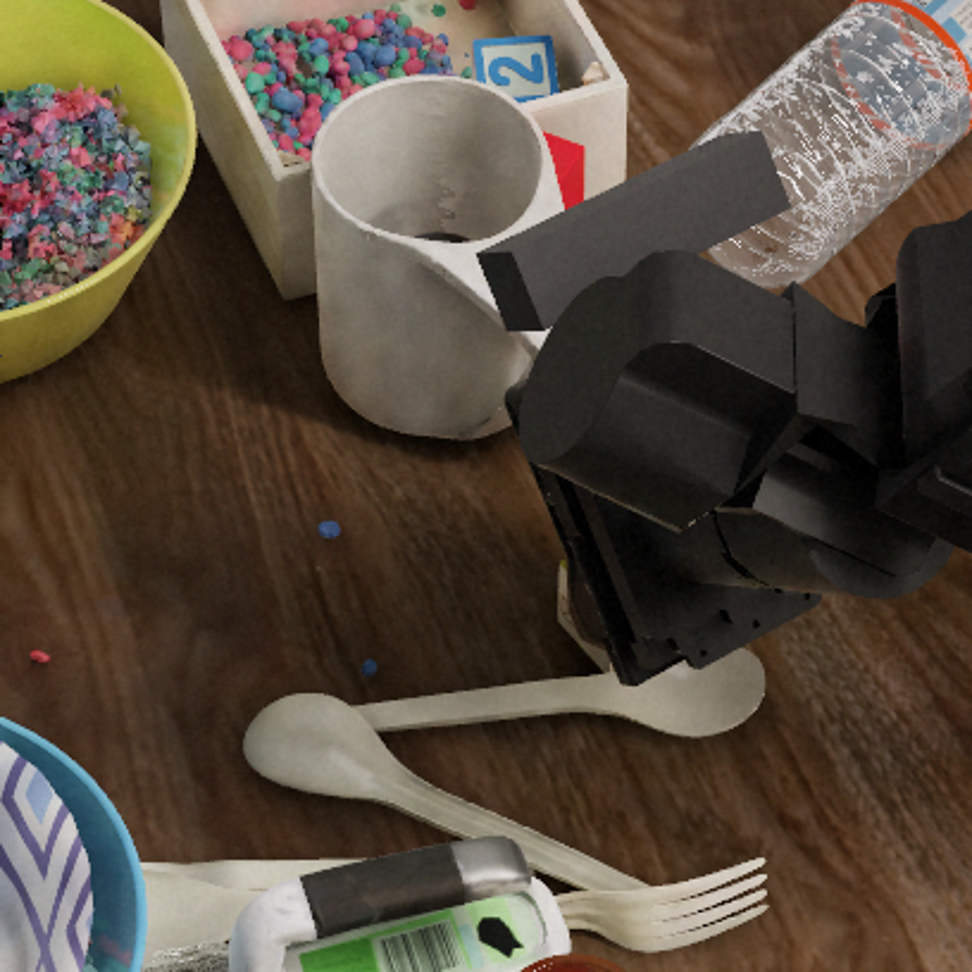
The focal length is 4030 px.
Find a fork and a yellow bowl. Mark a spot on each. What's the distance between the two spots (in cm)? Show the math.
Fork: at (611, 920), depth ≈ 125.6 cm
Yellow bowl: at (75, 39), depth ≈ 144.1 cm
Offset across the image ≈ 35.9 cm
Depth offset = 144.1 - 125.6 = 18.5 cm
Straight-line distance = √(offset across the image² + depth offset²) = √(35.9² + 18.5²) = 40.4 cm
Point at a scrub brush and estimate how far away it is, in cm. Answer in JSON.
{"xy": [282, 956], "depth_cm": 119.7}
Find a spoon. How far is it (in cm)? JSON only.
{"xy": [310, 749], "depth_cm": 129.3}
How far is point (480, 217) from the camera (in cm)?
140.8
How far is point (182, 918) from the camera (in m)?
1.254
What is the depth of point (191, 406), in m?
1.401
